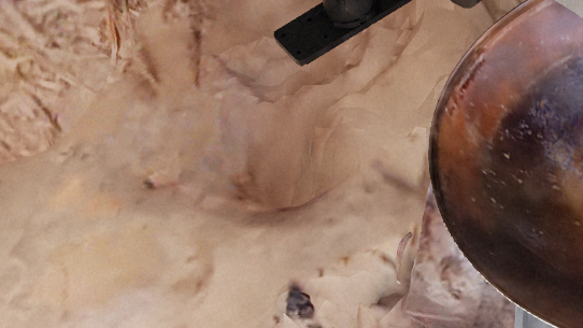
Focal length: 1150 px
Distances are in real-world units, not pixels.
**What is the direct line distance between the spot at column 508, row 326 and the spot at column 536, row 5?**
38cm

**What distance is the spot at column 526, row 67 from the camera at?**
129cm

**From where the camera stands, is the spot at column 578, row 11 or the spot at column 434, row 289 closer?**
the spot at column 578, row 11

